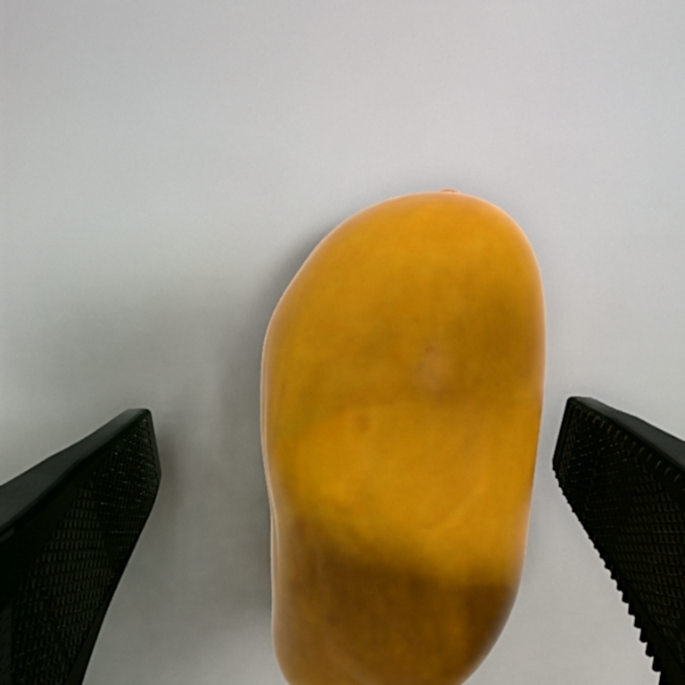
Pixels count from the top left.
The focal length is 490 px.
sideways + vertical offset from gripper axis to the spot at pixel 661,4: right: 75 millimeters and up: 97 millimeters
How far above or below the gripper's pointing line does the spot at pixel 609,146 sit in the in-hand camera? up: 64 millimeters
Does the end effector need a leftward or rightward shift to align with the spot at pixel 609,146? right
